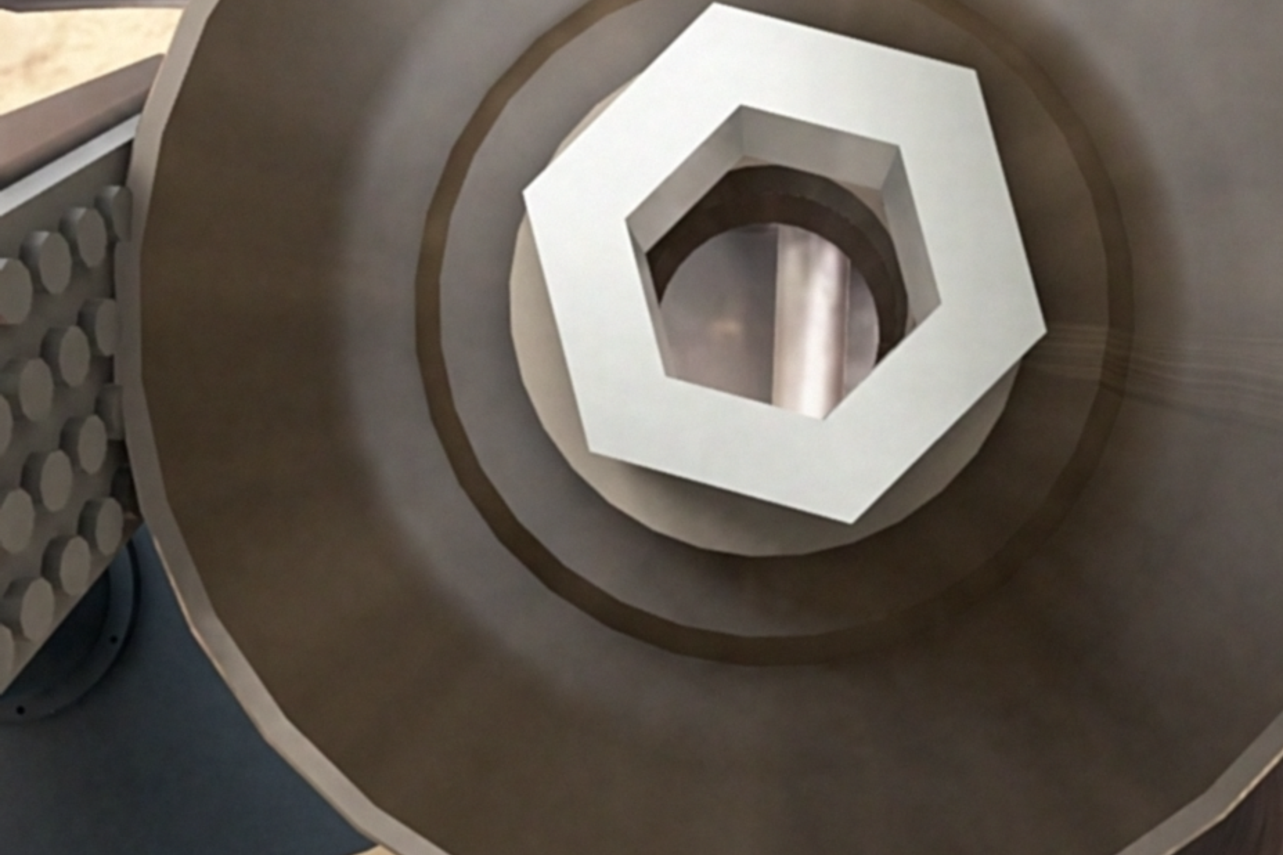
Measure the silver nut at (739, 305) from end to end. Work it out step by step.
Real size: about 2.5 cm
Edge pixels: (592, 452), (975, 72)
Size in the image = sqrt((975 - 592)^2 + (452 - 72)^2) = 540 px
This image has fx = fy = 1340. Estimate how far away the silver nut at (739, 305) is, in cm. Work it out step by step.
Distance from the camera = focal length * real size / size in the image = 1340 * 2.5 / 540 = 6.2 cm
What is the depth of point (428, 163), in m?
0.08
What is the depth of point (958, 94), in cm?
6.2
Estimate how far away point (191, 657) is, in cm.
98.7
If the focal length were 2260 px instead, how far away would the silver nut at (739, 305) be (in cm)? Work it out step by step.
Distance from the camera = focal length * real size / size in the image = 2260 * 2.5 / 540 = 10.5 cm
